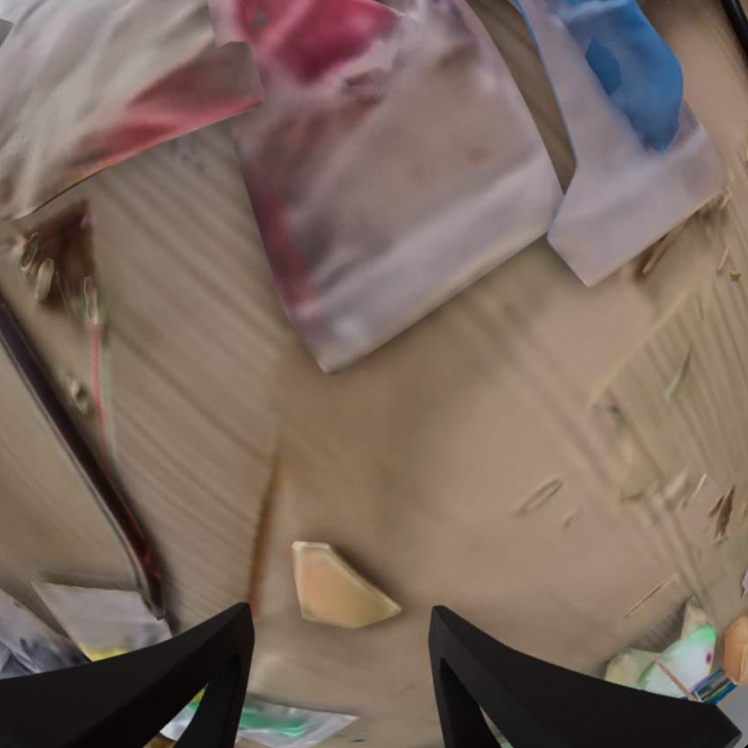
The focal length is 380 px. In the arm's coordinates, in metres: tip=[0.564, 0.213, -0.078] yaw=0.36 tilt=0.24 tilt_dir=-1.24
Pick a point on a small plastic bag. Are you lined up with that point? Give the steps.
Small plastic bag: pixel (258, 722)
Spot straight below the gripper: (341, 615)
Offset right in the image ≈ -0.039 m
Offset up in the image ≈ -0.094 m
Image right, in the arm's axes = (cos(yaw), sin(yaw)) = (cos(0.36), sin(0.36)) = (0.936, 0.352)
Image up, in the arm's axes = (-sin(yaw), cos(yaw)) = (-0.352, 0.936)
Move = offset right × image right + offset up × image up = -0.039 × (0.936, 0.352) + (-0.094) × (-0.352, 0.936) = (-0.003, -0.102) m
New position = tip + move = (0.564, 0.213) + (-0.003, -0.102) = (0.561, 0.111) m
Length of the move = √((-0.003)² + (-0.102)²) = 0.102 m
Lined up (within 0.02 m)? 0.102 ≥ 0.02, so no
